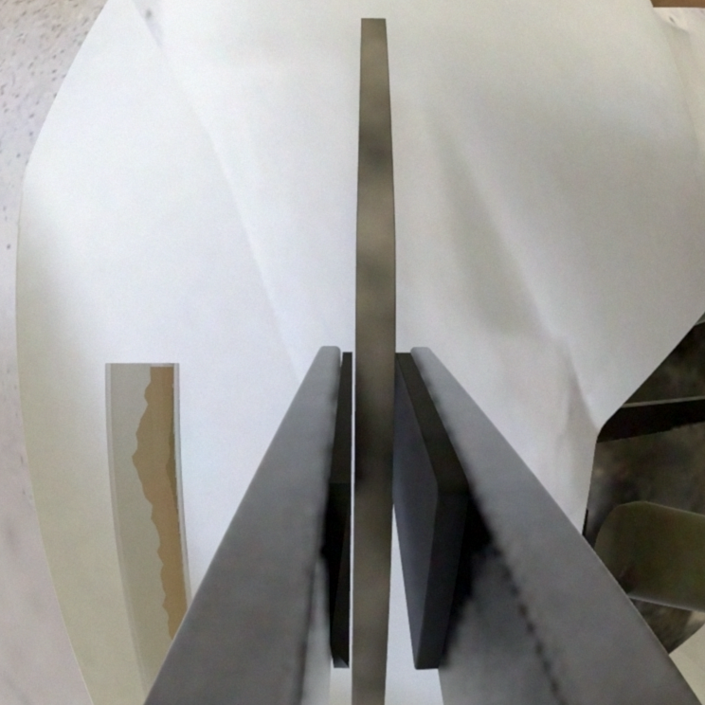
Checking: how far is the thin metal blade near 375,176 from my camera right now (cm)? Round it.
About 9 cm.
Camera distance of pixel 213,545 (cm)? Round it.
About 12 cm.
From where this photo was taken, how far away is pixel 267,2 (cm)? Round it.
About 12 cm.
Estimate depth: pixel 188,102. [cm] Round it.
About 12 cm.
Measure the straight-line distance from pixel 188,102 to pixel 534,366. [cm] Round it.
About 12 cm.
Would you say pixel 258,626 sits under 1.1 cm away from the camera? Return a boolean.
False
